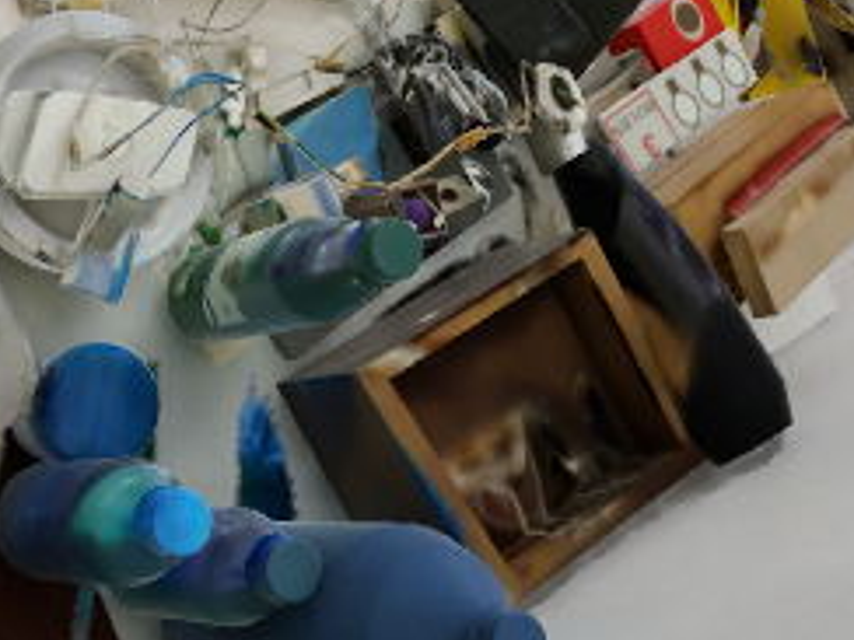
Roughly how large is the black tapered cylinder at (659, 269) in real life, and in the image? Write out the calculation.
Physical size ≈ 22.8 cm
Edges: (591, 147), (760, 450)
Size in the image = sqrt((760 - 591)^2 + (450 - 147)^2) = 347 px
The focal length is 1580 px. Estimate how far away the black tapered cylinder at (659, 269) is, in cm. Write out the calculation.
Distance from the camera = focal length * physical size / size in the image = 1580 * 22.8 / 347 = 103.8 cm
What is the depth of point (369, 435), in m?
0.953
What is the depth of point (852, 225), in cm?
113.6
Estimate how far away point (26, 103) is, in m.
0.891
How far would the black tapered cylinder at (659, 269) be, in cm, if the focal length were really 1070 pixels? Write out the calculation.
Distance from the camera = focal length * physical size / size in the image = 1070 * 22.8 / 347 = 70.3 cm
